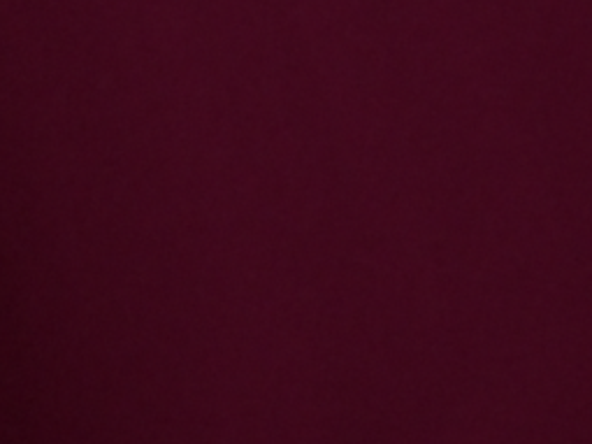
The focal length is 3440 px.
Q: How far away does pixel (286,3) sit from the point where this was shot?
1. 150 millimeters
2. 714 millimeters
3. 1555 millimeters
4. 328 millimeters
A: 4
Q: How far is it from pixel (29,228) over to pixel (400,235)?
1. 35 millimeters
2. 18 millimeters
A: 1
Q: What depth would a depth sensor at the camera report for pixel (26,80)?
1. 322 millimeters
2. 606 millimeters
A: 1
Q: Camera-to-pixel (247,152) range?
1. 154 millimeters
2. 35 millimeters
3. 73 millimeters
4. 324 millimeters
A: 4
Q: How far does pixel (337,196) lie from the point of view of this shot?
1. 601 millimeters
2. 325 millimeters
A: 2
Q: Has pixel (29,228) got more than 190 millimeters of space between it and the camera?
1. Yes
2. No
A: 1
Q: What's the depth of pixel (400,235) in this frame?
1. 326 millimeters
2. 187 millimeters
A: 1
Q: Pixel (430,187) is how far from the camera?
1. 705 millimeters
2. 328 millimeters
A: 2
